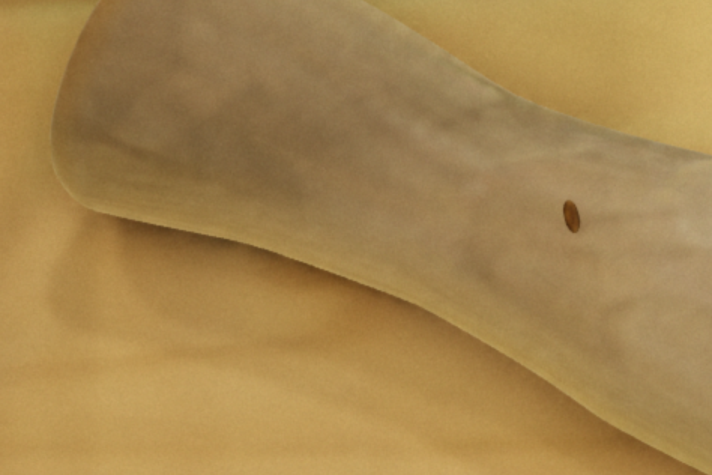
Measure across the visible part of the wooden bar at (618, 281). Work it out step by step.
True size ≈ 3.6 cm
Opposite edges: (569, 396), (677, 145)
Apparent size = √((677 − 569)² + (396 − 145)²) = 273 px
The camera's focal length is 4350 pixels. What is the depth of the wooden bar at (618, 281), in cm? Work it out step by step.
Distance = focal length × true size ÷ apparent size = 4350 × 3.6 ÷ 273 = 57.4 cm
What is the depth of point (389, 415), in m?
0.590
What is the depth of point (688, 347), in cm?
55.4
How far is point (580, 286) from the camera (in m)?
0.559
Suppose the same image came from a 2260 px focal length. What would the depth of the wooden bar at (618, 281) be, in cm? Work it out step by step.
Distance = focal length × true size ÷ apparent size = 2260 × 3.6 ÷ 273 = 29.8 cm
